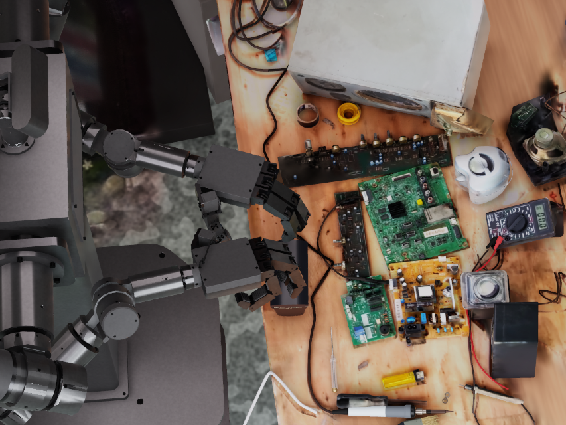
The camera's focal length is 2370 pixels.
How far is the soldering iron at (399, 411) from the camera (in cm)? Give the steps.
Actual span ≈ 21.7 cm
Edge pixels: (332, 411), (451, 411)
Span in pixels = 451 - 332 = 119 px
Distance from the camera = focal length · actual span / span in pixels = 2370 · 21.7 / 119 = 432.2 cm
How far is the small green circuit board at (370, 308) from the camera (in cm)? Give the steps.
Actual span ≈ 8.3 cm
Edge pixels: (345, 315), (388, 304)
Span in pixels = √((388 - 345)² + (315 - 304)²) = 44 px
Distance from the camera = focal length · actual span / span in pixels = 2370 · 8.3 / 44 = 447.1 cm
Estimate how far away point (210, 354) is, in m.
4.76
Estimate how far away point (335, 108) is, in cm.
462.3
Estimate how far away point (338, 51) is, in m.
4.43
